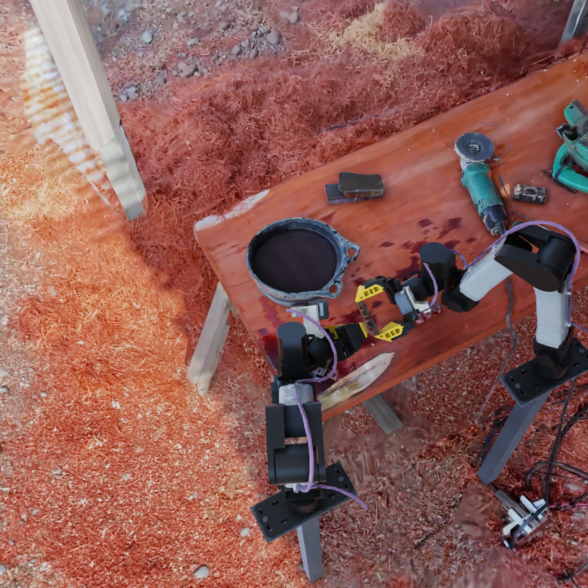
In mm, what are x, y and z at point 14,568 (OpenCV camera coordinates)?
(-853, 839, 2228)

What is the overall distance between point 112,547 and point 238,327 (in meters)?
0.826

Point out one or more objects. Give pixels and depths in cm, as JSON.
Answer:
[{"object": "small rectangular block", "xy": [528, 192], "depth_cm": 190.9}, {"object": "green electric planer", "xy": [572, 133], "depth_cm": 190.6}, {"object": "green angle grinder", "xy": [471, 164], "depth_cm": 190.4}, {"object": "sharpening stone", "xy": [356, 185], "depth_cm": 190.0}, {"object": "round tub", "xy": [298, 270], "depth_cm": 175.2}, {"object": "grinder cord", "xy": [511, 354], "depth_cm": 179.5}]

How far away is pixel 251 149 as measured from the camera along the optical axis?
8.990 ft

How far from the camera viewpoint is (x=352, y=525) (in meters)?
2.258

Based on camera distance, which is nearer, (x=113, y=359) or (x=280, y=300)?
(x=280, y=300)

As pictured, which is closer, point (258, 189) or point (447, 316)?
point (447, 316)

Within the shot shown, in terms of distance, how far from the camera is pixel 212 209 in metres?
2.601

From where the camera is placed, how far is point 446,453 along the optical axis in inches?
92.85

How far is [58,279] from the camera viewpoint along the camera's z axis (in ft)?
9.097

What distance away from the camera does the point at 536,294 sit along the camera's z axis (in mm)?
1405

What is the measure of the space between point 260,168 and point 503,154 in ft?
3.169

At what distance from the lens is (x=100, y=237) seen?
2.733m

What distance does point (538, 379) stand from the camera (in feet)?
5.300

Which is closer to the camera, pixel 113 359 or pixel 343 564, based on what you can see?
pixel 343 564

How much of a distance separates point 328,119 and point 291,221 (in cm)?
123.5

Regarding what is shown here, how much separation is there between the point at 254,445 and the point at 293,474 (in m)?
1.289

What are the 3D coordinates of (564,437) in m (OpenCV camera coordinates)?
(0.887, 0.471, 2.388)
